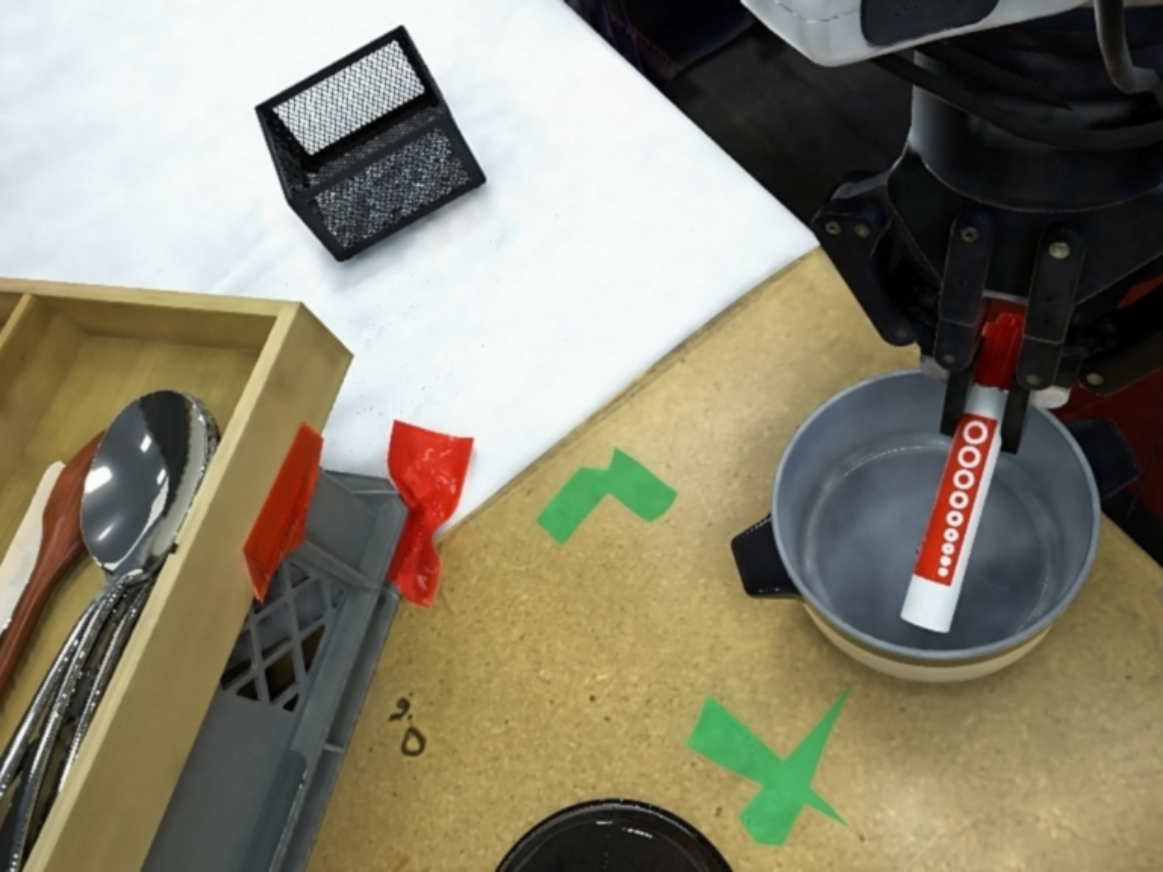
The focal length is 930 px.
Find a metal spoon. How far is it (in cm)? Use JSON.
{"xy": [146, 524], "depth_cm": 37.5}
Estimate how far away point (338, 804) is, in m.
0.443
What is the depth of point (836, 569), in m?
0.426
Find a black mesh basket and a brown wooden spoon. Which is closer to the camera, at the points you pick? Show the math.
Black mesh basket: at (291, 156), depth: about 62.4 cm
Brown wooden spoon: at (68, 491), depth: about 39.3 cm
Compare the depths: 39.3 < 62.4
Closer to the camera: brown wooden spoon
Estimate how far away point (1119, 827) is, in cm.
35.6
